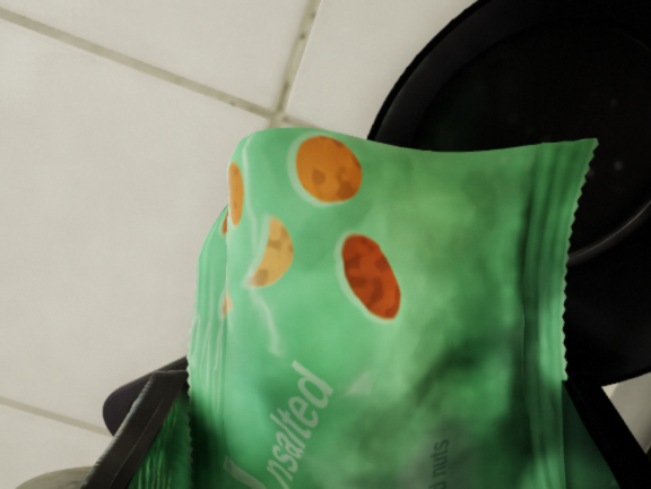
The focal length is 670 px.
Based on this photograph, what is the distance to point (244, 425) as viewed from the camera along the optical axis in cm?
11.4

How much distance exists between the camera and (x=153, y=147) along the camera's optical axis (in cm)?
18.2

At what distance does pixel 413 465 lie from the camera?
0.107 m

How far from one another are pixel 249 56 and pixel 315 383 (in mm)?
101

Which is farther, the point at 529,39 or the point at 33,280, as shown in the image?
the point at 33,280

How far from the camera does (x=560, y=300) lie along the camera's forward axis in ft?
0.383

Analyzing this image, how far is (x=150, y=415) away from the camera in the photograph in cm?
11.3

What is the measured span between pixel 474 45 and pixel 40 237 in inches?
5.02

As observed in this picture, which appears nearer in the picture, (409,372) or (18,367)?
(409,372)

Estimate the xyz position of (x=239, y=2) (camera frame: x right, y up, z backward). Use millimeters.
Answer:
(-21, 60, -168)

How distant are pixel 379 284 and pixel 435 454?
30 mm

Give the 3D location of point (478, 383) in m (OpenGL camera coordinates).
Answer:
(0.025, -0.023, -0.109)

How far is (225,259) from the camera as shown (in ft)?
0.366

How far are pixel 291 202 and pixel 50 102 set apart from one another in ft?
0.359

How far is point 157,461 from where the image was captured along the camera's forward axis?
0.350 feet

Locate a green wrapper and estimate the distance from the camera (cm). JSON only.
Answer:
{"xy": [384, 299], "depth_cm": 10.1}

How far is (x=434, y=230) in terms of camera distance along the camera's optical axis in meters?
0.105

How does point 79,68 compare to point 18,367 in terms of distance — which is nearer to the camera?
point 79,68
